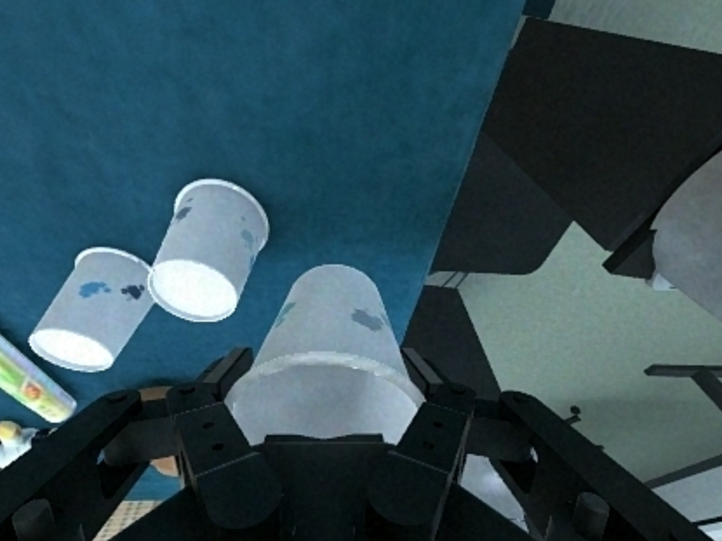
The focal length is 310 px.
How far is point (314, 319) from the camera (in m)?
0.12
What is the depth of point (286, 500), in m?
0.06
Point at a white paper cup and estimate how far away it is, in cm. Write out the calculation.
Position in the image: (93, 336)
Edge pixels: (65, 366), (131, 254)
Span in pixels = √((131 - 65)² + (366 - 254)²) = 130 px
Real span ≈ 10.5 cm
Distance from the camera = focal length × real span / span in pixels = 310 × 10.5 / 130 = 25.0 cm
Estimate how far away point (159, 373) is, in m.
0.42
